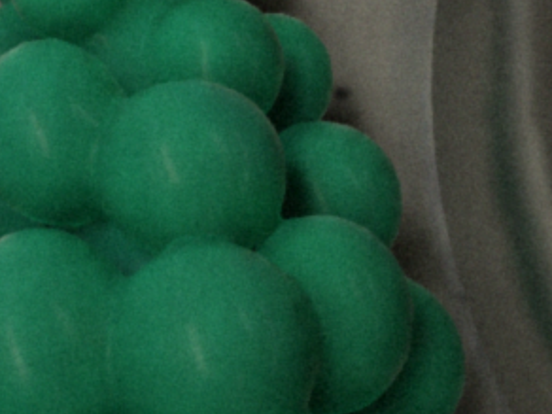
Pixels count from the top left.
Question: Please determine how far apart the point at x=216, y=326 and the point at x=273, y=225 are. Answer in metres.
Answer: 0.013 metres

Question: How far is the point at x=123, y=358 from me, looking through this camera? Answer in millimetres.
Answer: 82 millimetres

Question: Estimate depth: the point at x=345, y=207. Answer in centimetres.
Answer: 9.9 centimetres

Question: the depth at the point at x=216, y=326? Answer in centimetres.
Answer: 8.0 centimetres

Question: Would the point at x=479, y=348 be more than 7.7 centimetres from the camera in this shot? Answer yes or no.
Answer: Yes

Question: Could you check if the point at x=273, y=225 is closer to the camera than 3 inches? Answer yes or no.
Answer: No

